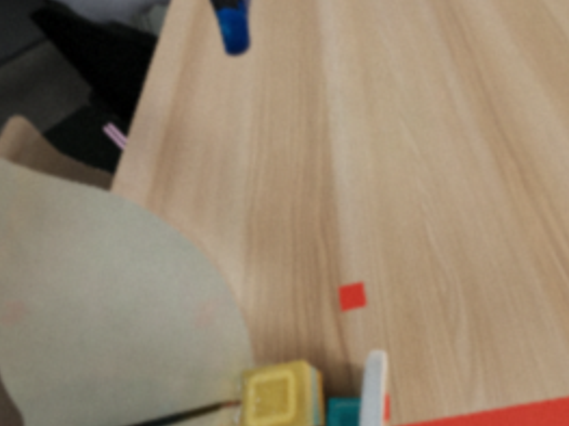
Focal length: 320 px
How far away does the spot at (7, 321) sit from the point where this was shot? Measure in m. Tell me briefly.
The depth of the spot at (7, 321) is 0.08 m.
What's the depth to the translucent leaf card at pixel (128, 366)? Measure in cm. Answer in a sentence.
The camera is separated from the translucent leaf card at pixel (128, 366) by 11 cm.
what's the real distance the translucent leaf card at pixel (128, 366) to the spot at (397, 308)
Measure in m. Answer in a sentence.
Going straight from the translucent leaf card at pixel (128, 366) to the spot at (397, 308) covers 0.18 m.
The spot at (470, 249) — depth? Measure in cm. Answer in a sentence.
The range from the camera to the spot at (470, 249) is 23 cm.
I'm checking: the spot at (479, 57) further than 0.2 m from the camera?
Yes.
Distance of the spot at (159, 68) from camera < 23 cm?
No.
